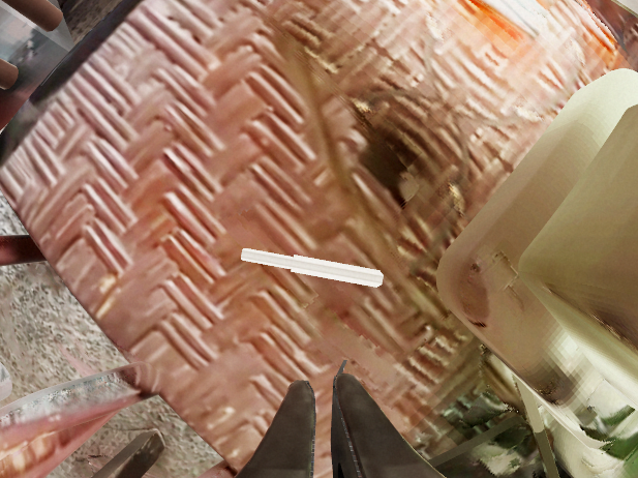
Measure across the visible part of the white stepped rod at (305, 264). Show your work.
Actual size ≈ 6.6 cm
Edges: (242, 253), (382, 279)
Size in the image = sqrt((382 - 242)^2 + (279 - 253)^2) = 142 px
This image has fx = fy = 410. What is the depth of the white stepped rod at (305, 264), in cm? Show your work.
Distance from the camera = focal length * actual size / size in the image = 410 * 6.6 / 142 = 19.1 cm
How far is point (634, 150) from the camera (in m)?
0.11
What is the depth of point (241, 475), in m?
0.04
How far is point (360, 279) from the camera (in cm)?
18.5
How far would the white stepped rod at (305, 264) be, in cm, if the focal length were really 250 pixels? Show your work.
Distance from the camera = focal length * actual size / size in the image = 250 * 6.6 / 142 = 11.6 cm
